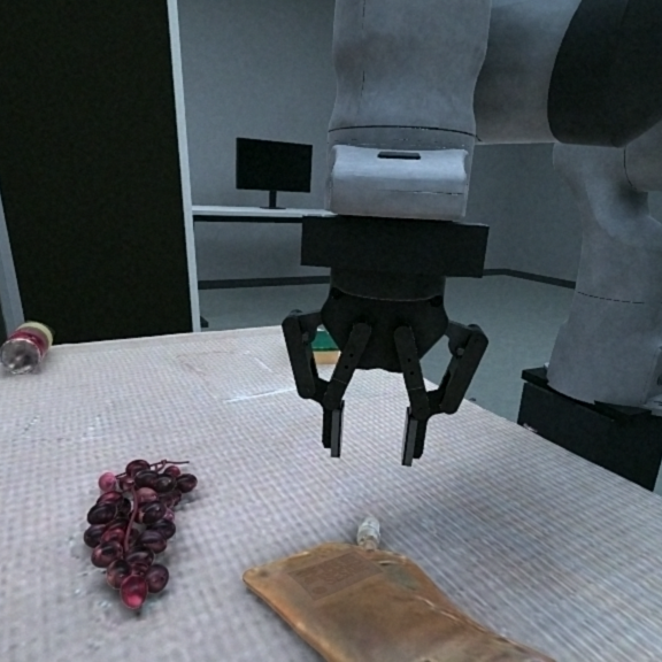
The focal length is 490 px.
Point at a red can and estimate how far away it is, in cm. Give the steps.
Pixel: (13, 355)
Opposite edges: (13, 333), (41, 361)
Apparent size = sqrt((41 - 13)**2 + (361 - 333)**2) = 40 px
Physical size ~ 5.7 cm
Distance = focal length * physical size / apparent size = 490 * 5.7 / 40 = 69.8 cm
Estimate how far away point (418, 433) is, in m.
0.342
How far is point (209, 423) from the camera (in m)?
0.566
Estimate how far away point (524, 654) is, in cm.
26.6
